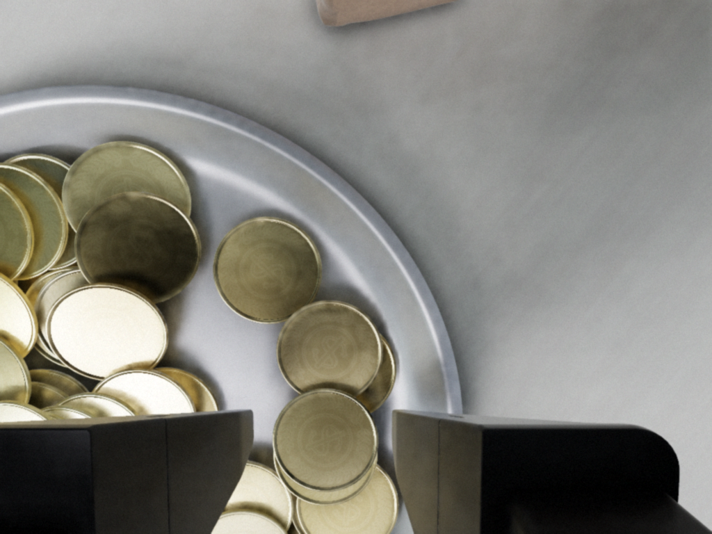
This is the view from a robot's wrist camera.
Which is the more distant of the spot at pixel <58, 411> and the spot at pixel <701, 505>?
the spot at pixel <701, 505>
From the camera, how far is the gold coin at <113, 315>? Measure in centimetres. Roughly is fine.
roughly 13 centimeters
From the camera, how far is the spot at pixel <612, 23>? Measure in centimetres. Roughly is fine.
roughly 14 centimeters
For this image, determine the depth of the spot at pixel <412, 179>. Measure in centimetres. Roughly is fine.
roughly 14 centimeters
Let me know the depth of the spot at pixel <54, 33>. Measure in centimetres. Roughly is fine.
roughly 13 centimeters
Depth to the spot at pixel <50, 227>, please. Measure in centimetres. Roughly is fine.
roughly 13 centimeters
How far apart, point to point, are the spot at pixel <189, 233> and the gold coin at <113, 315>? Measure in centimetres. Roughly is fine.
roughly 3 centimeters
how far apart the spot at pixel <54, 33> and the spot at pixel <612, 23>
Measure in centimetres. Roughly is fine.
roughly 17 centimeters
